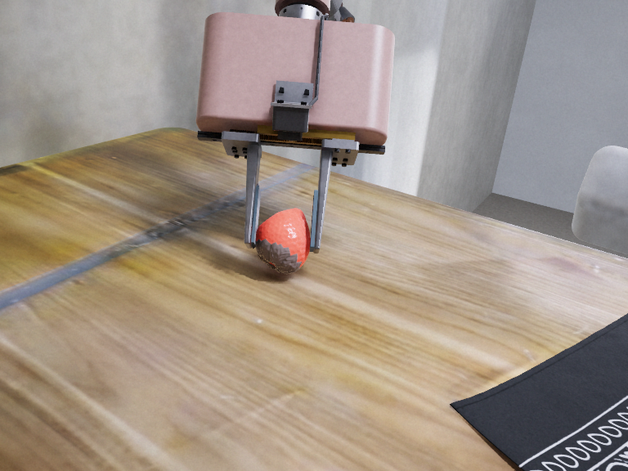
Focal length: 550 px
Input: From this vantage point, how far off is the spot at pixel [440, 124]? In millimetres, please. Return JSON.
Output: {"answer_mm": 1985}
Input: which one is more distant the spot at pixel [320, 221] or the spot at pixel [86, 456]
Return JSON.
Output: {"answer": "spot at pixel [320, 221]"}
Input: the depth at the spot at pixel [382, 192]? In millimetres, please. Return JSON.
Output: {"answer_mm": 581}
